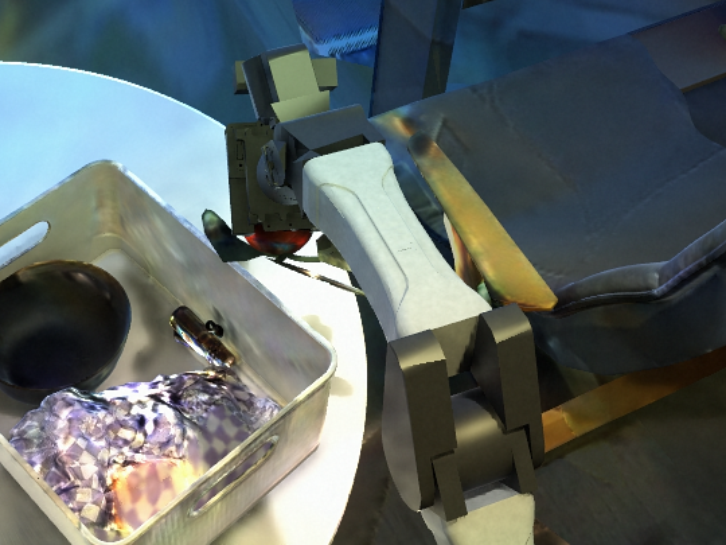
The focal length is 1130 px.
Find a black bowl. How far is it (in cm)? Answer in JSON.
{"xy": [81, 330], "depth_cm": 129.0}
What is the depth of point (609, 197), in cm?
196.2
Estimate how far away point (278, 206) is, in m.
1.01
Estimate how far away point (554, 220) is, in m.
1.92
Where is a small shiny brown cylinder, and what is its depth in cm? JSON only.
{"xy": [207, 342], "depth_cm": 126.1}
